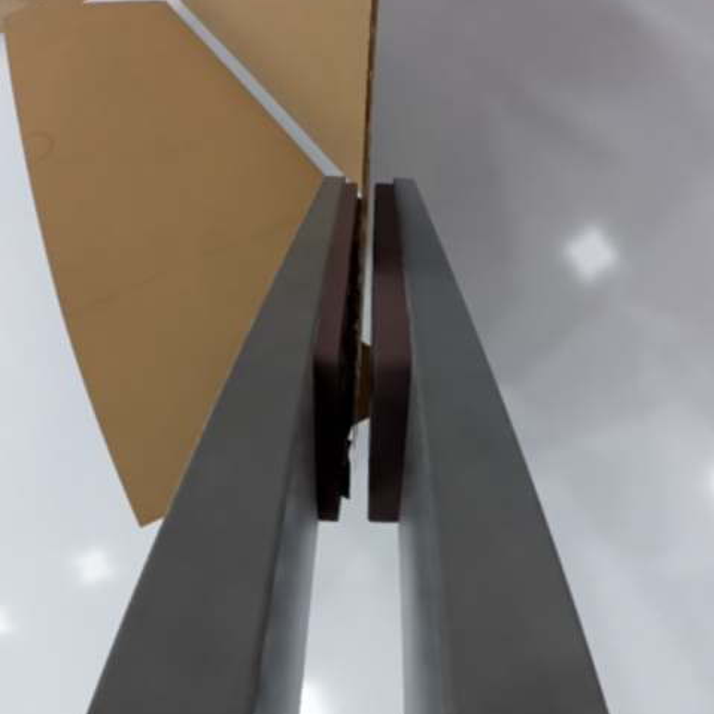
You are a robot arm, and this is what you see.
further back: the point at (437, 489) or the point at (201, 58) = the point at (201, 58)
depth to the point at (218, 39) = 20 centimetres
range to the point at (348, 218) = 7 centimetres
camera range to the point at (358, 94) = 13 centimetres
